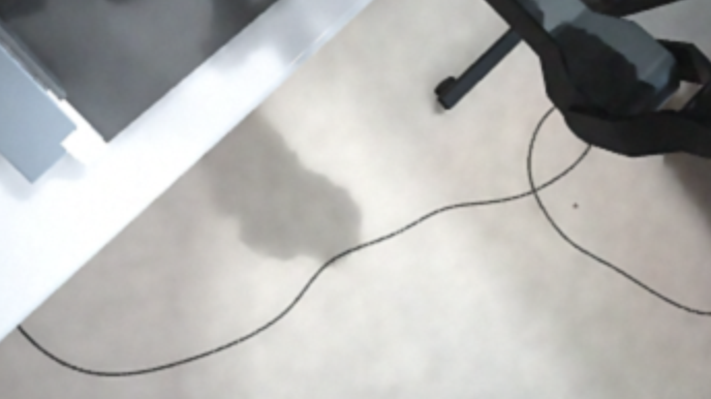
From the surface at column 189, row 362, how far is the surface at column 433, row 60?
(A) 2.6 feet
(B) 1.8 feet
A
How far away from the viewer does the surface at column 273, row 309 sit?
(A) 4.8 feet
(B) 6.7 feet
A
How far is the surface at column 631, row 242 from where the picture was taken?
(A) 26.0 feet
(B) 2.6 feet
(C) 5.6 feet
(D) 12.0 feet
C
